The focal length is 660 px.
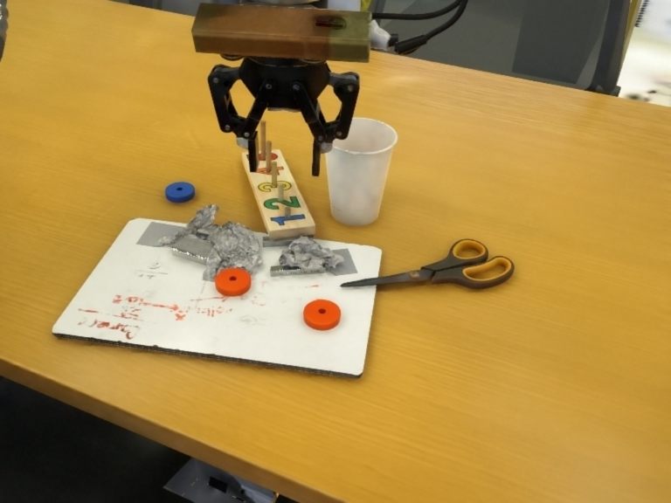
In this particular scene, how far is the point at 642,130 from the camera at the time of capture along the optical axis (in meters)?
1.041

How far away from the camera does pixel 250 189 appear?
0.862 m

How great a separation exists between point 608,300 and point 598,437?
192 mm

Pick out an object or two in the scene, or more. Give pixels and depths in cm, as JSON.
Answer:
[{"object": "white board", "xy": [158, 285], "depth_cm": 69.0}, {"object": "large grey crumpled tape", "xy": [238, 246], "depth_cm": 73.5}, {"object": "wooden number peg board", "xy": [274, 210], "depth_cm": 77.9}, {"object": "orange disc", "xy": [243, 278], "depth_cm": 69.0}, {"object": "small grey crumpled tape", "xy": [309, 249], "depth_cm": 72.9}, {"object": "white cup", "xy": [372, 145], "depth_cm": 80.8}]

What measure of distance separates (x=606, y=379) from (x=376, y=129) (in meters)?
0.380

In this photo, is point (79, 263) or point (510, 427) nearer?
point (510, 427)

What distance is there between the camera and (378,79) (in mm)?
1169

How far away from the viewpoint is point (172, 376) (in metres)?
0.603

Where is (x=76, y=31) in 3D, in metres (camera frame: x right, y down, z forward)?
(-0.510, -0.433, 1.304)

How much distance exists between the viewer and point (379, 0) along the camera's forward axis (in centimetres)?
128.0

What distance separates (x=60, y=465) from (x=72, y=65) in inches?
40.40

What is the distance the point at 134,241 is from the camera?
0.750 m

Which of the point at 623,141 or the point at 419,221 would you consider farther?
the point at 623,141

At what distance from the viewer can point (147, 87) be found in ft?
3.626

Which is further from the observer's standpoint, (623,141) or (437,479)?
(623,141)

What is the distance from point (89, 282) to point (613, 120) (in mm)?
834

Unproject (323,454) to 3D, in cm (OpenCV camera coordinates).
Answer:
(-1.0, 16.6, 54.3)

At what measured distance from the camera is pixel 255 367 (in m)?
0.616
